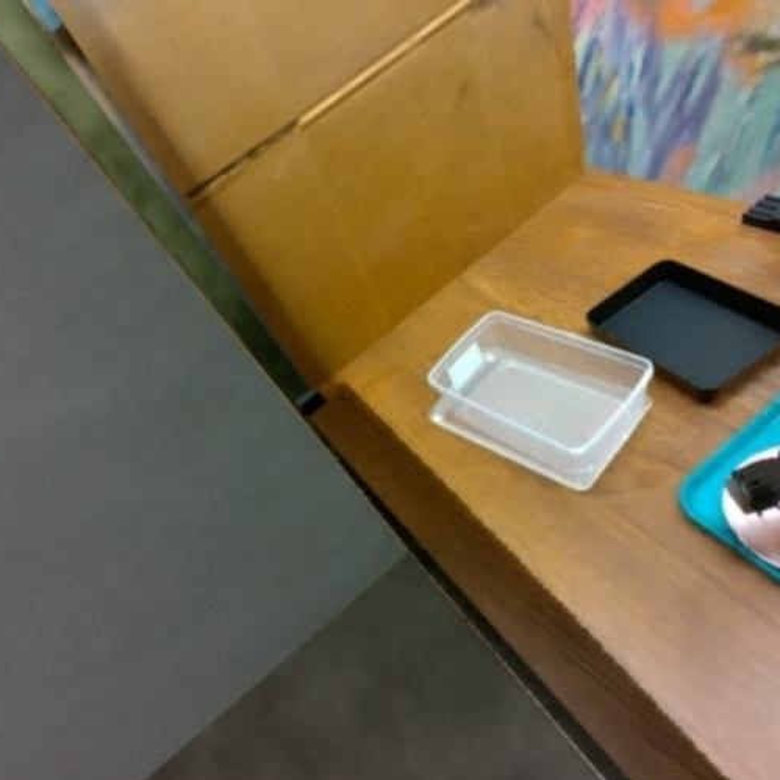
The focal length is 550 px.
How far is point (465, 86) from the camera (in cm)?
102.0
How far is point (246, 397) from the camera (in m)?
1.151
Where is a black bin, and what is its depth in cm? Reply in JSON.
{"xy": [702, 324], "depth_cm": 90.8}
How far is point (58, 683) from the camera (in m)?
1.295
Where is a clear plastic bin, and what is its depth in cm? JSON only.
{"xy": [474, 390], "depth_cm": 102.0}
